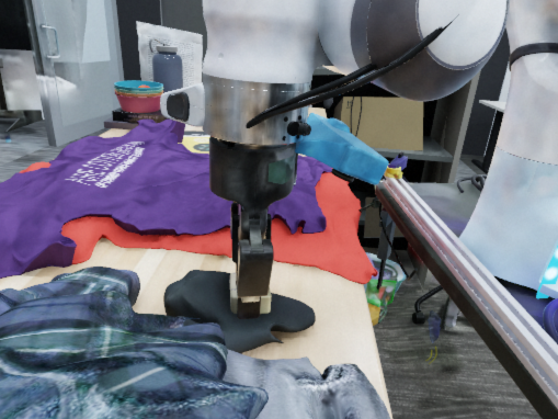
Where along the depth axis is the teal bowl seen at (133, 85), counting from the camera, in mm? Reply in plain English.
About 1129 mm.
Tell me the depth offset from the spot at (349, 367) to the spot at (501, 416). (Unit: mm) Reply in plain English.
Close to 1236 mm.
Which is farther out, the water bottle seen at (166, 70) or the spot at (457, 303)? Reply in plain English.
The farther one is the water bottle seen at (166, 70).
